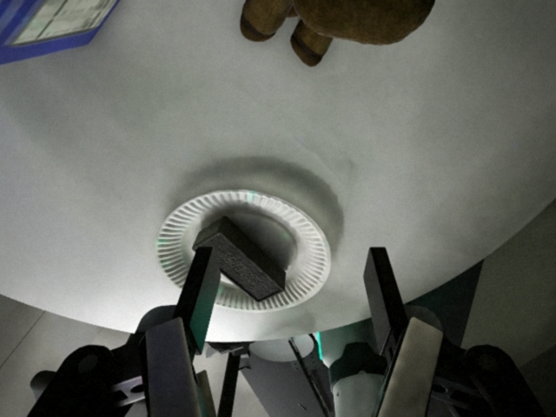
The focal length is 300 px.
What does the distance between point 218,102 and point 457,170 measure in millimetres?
264

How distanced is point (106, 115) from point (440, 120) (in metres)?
0.330

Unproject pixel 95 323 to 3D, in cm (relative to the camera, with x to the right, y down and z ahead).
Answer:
(-30.4, 19.3, 52.0)

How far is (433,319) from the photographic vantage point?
0.101 m

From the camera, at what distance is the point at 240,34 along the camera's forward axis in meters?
0.253

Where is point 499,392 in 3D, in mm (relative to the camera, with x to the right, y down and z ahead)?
(61, 51, 77)

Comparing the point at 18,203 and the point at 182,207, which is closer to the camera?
the point at 182,207

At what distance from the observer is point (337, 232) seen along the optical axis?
0.377 m

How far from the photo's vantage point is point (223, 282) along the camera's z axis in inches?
17.44

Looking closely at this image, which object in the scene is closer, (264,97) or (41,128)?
(264,97)

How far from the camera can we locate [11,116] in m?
0.310

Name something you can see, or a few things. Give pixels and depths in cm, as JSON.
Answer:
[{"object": "black block", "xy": [259, 267], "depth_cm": 37.0}]

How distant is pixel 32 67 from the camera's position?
0.281 meters

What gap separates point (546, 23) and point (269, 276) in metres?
0.367

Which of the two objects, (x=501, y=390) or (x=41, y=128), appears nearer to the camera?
(x=501, y=390)

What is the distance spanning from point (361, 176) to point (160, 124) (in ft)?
0.715

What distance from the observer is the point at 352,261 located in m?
0.408

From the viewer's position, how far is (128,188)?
35.3 centimetres
